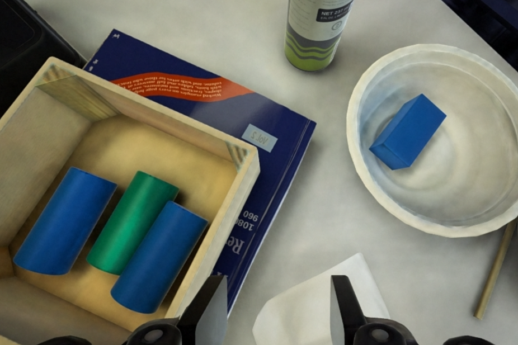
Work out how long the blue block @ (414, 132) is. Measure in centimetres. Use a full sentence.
The longest visible dimension of the blue block @ (414, 132) is 6.6 cm.

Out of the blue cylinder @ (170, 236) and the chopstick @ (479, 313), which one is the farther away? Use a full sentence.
Of the blue cylinder @ (170, 236) and the chopstick @ (479, 313), the more remote from the camera is the chopstick.

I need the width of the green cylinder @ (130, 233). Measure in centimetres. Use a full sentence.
The span of the green cylinder @ (130, 233) from edge to edge is 2.5 cm.

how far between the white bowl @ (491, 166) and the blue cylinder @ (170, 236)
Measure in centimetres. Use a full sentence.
The vector from the white bowl @ (491, 166) to the blue cylinder @ (170, 236) has a length of 26.2 cm.

